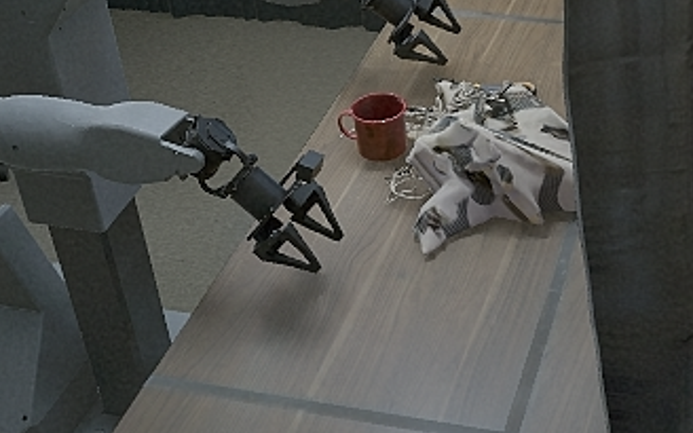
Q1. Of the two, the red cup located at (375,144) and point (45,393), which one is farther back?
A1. Measured from the camera, the farther of the red cup located at (375,144) and point (45,393) is point (45,393).

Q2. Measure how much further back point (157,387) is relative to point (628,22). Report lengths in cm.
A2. Point (157,387) is more remote from the camera than point (628,22) by 68 cm.

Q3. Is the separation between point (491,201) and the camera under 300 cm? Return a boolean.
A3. true

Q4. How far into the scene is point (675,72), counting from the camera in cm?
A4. The depth of point (675,72) is 101 cm.

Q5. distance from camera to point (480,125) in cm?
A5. In this image, the depth of point (480,125) is roughly 185 cm.

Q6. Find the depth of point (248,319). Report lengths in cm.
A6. Looking through the camera, point (248,319) is about 172 cm away.

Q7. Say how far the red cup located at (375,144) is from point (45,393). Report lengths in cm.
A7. The distance separating the red cup located at (375,144) and point (45,393) is roughly 86 cm.

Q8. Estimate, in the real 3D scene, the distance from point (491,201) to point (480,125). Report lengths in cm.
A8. Point (480,125) lies at a distance from point (491,201) of about 12 cm.

